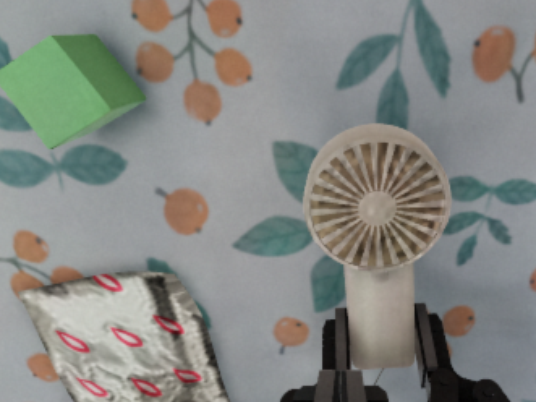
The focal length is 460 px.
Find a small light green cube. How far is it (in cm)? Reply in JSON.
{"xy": [62, 98], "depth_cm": 20.1}
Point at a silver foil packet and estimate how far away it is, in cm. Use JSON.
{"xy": [127, 362], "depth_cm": 29.4}
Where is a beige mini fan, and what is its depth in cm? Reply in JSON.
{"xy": [397, 206], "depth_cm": 19.7}
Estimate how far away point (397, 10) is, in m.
0.221
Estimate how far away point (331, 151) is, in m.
0.190
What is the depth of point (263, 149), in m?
0.248
